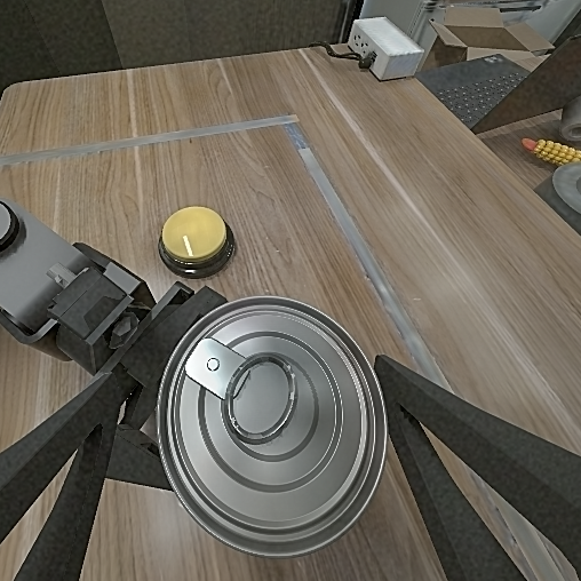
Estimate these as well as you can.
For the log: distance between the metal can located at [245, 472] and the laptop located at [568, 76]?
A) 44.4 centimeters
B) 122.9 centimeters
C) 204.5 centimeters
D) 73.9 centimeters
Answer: D
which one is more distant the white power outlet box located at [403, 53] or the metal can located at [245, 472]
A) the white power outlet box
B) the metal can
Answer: A
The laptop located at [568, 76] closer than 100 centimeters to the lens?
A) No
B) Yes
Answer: B
